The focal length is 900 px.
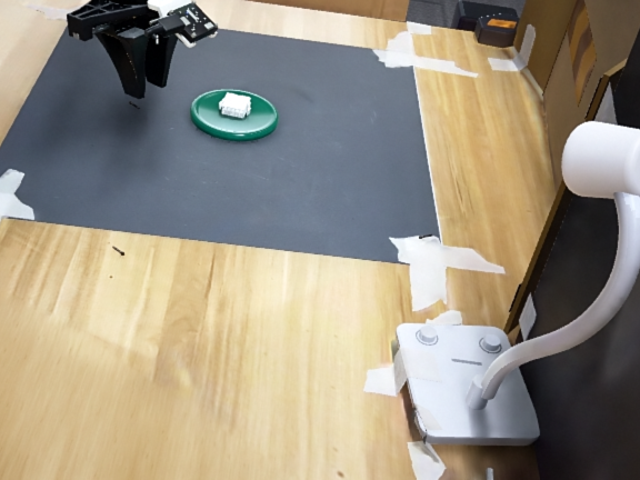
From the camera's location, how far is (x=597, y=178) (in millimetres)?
459

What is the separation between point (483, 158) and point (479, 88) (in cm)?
15.0

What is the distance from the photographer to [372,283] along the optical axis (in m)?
0.736

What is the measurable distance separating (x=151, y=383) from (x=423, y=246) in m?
0.281

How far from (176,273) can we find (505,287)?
272mm

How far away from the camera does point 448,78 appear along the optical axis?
1043 millimetres

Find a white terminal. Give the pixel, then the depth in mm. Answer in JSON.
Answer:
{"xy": [238, 103], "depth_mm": 891}

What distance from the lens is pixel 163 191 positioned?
790 mm

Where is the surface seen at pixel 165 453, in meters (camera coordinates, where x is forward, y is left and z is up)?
(0.573, 0.099, -0.136)

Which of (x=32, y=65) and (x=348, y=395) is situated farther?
(x=32, y=65)

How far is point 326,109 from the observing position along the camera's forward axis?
94.5 centimetres

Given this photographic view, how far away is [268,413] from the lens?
612mm

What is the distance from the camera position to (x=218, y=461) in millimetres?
575

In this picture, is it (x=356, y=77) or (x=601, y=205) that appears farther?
(x=356, y=77)

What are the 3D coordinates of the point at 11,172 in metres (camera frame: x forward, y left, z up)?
(0.778, 0.268, 0.059)

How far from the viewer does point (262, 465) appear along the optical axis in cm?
57.8

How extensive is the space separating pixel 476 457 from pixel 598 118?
23.7 centimetres

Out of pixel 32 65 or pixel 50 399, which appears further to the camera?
pixel 32 65
